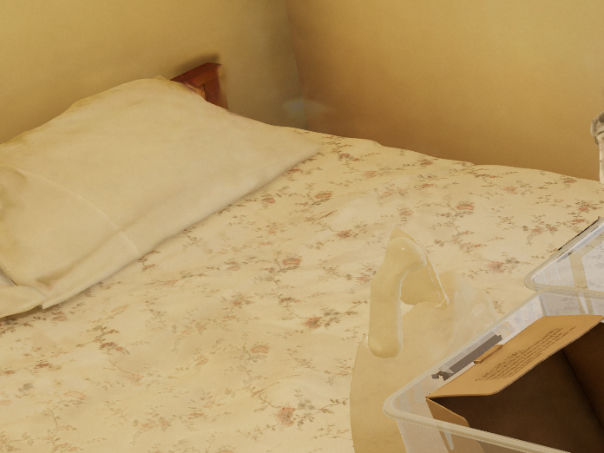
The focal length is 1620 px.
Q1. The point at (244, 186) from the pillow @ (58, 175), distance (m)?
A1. 0.43 meters

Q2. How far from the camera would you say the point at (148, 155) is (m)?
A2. 3.26 meters

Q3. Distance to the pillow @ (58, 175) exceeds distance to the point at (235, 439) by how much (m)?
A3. 0.59 meters

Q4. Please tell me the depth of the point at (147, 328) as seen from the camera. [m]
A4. 2.85 meters

